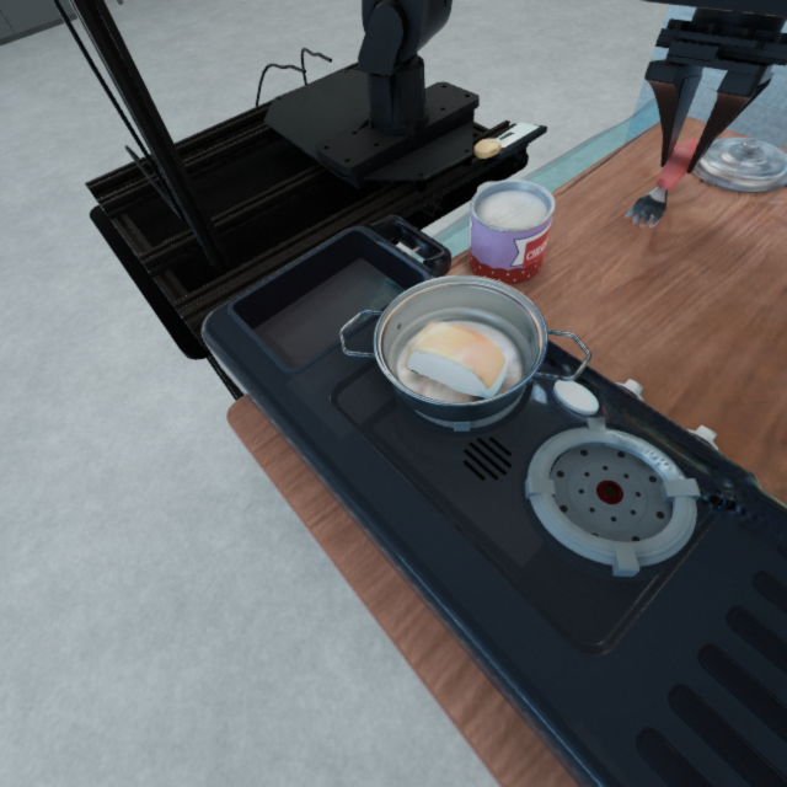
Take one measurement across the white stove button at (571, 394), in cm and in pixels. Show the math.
Physical span ≈ 2.8 cm
Edge pixels: (554, 386), (597, 408)
Span in the image = sqrt((597 - 554)^2 + (408 - 386)^2) = 48 px
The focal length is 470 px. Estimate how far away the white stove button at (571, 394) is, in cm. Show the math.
Distance = focal length * physical span / span in the image = 470 * 2.8 / 48 = 27.4 cm
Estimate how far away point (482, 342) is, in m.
0.267
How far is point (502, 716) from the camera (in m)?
0.236
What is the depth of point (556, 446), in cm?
26.2
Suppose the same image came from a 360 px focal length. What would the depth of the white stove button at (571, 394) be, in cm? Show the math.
Distance = focal length * physical span / span in the image = 360 * 2.8 / 48 = 21.0 cm
